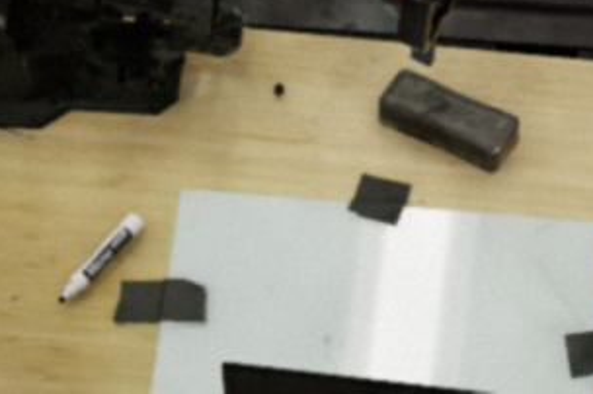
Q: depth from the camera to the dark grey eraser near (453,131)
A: 4.43 meters.
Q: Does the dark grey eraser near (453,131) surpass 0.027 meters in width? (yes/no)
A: Yes.
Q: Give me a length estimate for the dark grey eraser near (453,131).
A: 0.13 meters.
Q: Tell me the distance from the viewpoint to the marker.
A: 4.33 meters.
